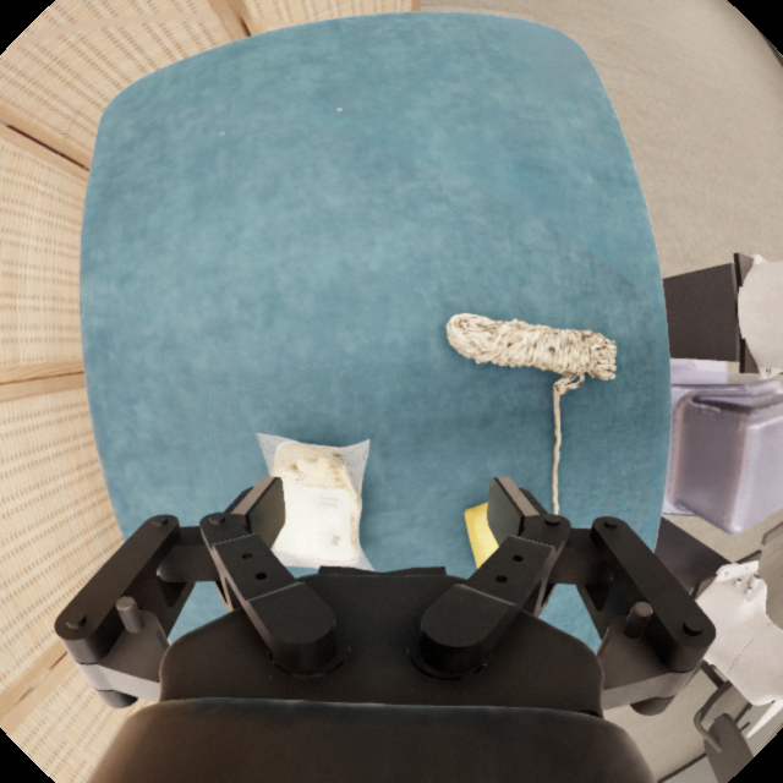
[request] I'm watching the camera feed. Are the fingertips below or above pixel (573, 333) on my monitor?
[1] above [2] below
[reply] 2
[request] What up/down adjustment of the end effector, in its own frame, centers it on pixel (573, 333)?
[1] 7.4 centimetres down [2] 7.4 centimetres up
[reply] 2
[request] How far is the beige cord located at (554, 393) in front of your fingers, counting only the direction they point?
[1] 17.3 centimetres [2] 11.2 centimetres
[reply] 1
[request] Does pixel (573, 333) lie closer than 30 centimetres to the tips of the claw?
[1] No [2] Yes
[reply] 2
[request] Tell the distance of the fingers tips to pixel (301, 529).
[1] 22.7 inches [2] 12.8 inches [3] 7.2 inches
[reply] 3
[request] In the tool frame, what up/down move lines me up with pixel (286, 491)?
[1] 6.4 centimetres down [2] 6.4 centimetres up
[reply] 1
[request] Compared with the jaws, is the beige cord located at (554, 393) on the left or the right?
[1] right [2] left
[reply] 1
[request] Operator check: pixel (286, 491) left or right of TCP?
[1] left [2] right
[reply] 1
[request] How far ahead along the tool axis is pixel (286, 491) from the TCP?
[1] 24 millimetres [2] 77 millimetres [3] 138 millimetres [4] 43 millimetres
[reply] 3
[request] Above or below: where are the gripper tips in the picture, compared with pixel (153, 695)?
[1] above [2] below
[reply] 1
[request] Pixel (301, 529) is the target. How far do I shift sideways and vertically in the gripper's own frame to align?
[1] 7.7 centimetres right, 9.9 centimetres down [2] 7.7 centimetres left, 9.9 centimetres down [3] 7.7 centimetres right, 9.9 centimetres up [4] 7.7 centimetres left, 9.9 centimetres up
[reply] 2
